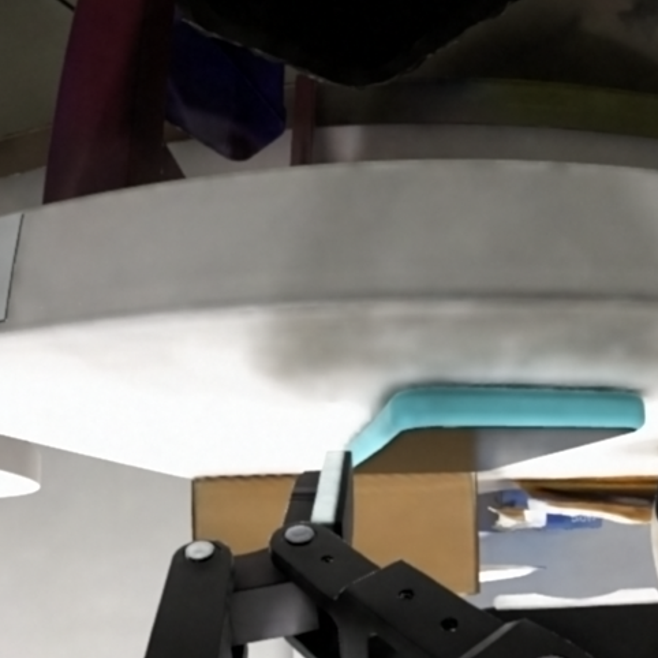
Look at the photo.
Question: What is the depth value of the teal phone @ [531, 429]?
Answer: 14.2 centimetres

Question: What's the distance to the spot at [437, 318] from the camera position?
Answer: 9.8 centimetres

Question: Quick one: depth of the spot at [344, 579]?
Answer: 9.5 centimetres

Question: How much is the distance from the spot at [630, 71] to the teal phone @ [531, 429]?
Answer: 108.0 centimetres

Question: Which sits closer to the camera, the spot at [53, 369] or the spot at [48, 67], in this frame?
Answer: the spot at [53, 369]

Question: which is nearer, the spot at [630, 71] or the spot at [49, 298]
Answer: the spot at [49, 298]

